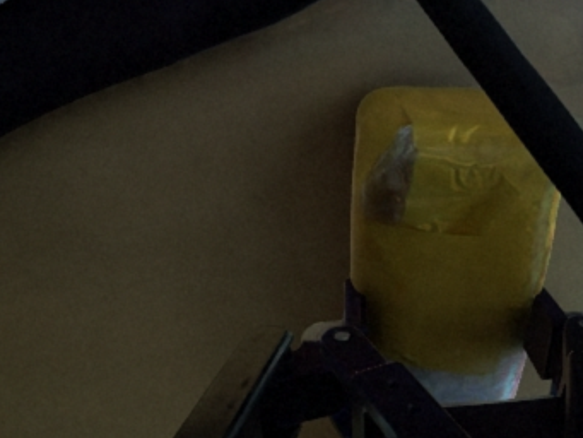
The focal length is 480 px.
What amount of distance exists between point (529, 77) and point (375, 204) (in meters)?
0.09

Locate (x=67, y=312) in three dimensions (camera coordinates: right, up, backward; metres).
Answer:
(-0.100, -0.037, -0.194)

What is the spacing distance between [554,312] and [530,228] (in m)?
0.03

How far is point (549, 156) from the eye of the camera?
0.122ft

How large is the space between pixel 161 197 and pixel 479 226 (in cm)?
11.4

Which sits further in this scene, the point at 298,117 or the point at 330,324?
the point at 298,117

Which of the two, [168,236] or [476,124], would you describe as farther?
[168,236]

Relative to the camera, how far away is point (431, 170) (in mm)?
117

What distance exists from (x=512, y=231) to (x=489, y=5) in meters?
0.09

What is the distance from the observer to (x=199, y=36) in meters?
0.13

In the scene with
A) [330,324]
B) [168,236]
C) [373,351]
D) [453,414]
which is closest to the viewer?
[453,414]

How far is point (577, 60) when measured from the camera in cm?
17.2

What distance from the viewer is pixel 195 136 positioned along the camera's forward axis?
16.9 centimetres

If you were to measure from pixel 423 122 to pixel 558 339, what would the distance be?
0.07 m

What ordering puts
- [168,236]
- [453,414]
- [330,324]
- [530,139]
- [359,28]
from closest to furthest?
[530,139] → [453,414] → [330,324] → [359,28] → [168,236]

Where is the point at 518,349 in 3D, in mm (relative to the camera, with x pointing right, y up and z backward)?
(77, -43, -145)

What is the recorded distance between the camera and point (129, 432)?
23.3 cm

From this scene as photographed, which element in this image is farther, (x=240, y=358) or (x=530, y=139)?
(x=240, y=358)

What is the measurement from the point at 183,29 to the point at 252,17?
0.064 feet

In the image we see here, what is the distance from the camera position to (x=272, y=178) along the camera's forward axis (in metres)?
0.18

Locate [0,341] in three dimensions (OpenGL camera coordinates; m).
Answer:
(-0.140, -0.051, -0.194)

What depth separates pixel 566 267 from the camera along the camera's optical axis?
22.6 cm

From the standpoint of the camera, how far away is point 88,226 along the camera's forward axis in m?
0.18
